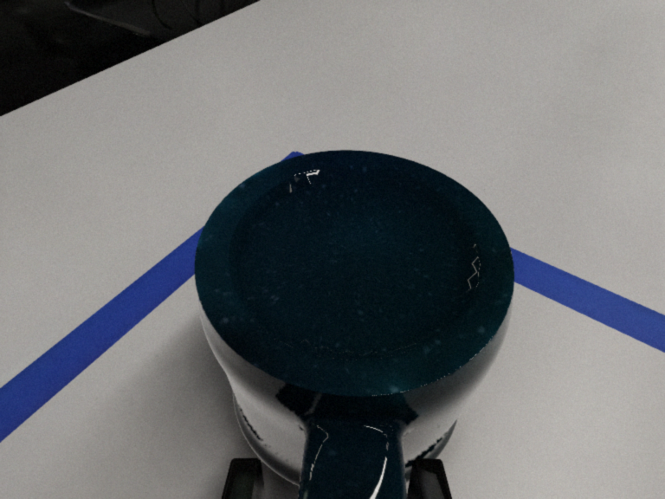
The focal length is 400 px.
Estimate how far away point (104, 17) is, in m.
0.928
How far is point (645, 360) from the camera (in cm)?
19.4
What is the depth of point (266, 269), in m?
0.122
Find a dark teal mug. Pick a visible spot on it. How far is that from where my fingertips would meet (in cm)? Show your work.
Where the fingertips would meet: at (336, 473), depth ≈ 11.1 cm
Dark teal mug: at (324, 294), depth ≈ 11.4 cm
Ahead = object depth − fingertip depth = 11.4 − 11.1 = 0.3 cm
Right of the fingertips ≈ -0.3 cm
Down from the fingertips ≈ -4.9 cm
Straight-line distance = √(ahead² + right² + down²) = √(0.3² + (-0.3)² + (-4.9)²) = 4.9 cm
